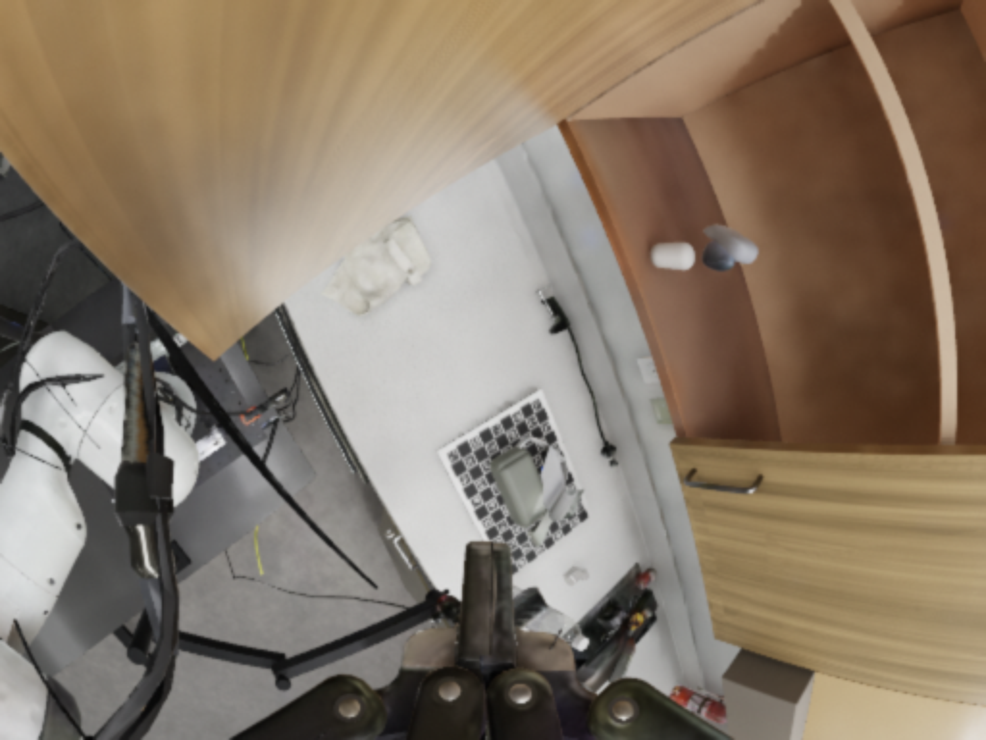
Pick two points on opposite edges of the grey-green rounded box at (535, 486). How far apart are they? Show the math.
Physical span: about 19.9 cm
Edge pixels: (504, 452), (564, 518)
Apparent span = sqrt((564 - 504)^2 + (518 - 452)^2) = 89 px
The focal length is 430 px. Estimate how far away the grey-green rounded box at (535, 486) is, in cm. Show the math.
Distance from the camera = focal length * physical span / apparent span = 430 * 19.9 / 89 = 96.1 cm
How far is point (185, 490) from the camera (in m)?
0.373
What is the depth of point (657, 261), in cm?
51.0
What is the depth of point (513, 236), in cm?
104.9
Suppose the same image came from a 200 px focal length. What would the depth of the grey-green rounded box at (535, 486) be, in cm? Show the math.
Distance from the camera = focal length * physical span / apparent span = 200 * 19.9 / 89 = 44.7 cm
